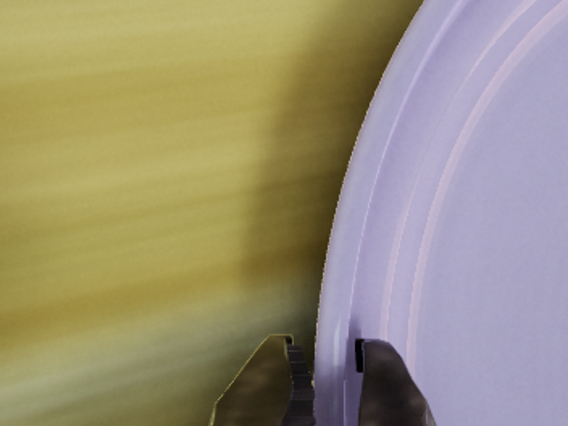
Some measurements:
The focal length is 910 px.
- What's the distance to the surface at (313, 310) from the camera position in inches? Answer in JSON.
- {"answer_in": 5.7}
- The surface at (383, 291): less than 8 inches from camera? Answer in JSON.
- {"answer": true}
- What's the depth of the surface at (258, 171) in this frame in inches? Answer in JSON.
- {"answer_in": 5.6}
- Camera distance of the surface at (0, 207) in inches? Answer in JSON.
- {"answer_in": 5.1}
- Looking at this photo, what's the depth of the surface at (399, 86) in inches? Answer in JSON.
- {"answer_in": 4.9}
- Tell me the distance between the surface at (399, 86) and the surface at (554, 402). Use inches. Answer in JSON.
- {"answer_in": 2.7}
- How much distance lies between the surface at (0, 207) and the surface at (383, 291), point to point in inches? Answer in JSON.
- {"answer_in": 2.2}
